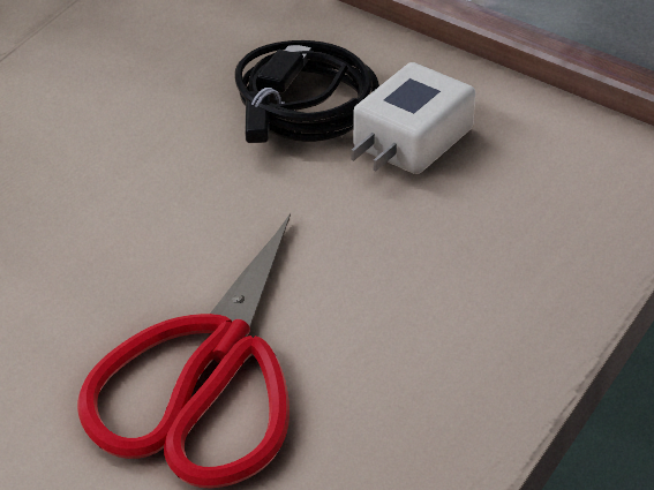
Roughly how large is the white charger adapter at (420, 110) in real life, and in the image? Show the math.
Actual size ≈ 5.4 cm
Edges: (371, 154), (457, 79)
Size in pixels = √((457 - 371)² + (154 - 79)²) = 114 px
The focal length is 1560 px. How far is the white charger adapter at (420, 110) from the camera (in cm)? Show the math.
Depth = focal length · actual size / size in pixels = 1560 · 5.4 / 114 = 73.9 cm
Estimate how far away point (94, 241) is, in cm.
71.5
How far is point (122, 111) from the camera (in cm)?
78.5
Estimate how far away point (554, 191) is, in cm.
71.7
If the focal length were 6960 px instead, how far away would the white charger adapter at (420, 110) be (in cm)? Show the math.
Depth = focal length · actual size / size in pixels = 6960 · 5.4 / 114 = 329.7 cm
